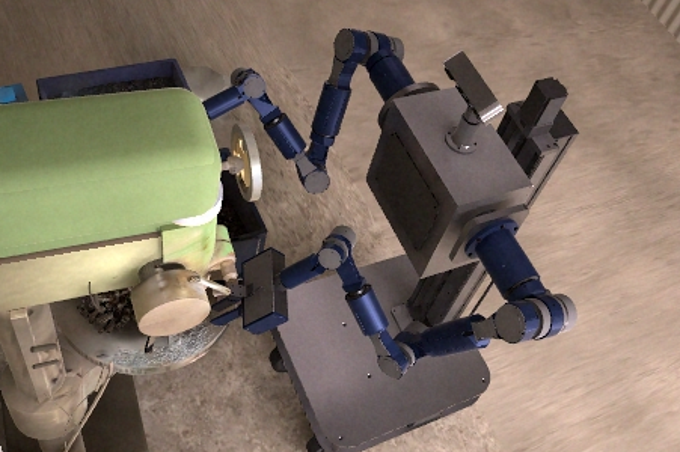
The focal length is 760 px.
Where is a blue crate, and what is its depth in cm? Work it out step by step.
Position in the image: (151, 70)
Edges: (36, 84), (183, 74)
Size in pixels = √((183 − 36)² + (84 − 74)²) = 147 px
Actual size ≈ 41.4 cm
Depth = focal length × actual size ÷ size in pixels = 760 × 41.4 ÷ 147 = 214.0 cm
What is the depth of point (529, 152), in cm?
164.7
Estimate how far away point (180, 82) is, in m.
2.322
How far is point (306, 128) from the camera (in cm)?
316.2
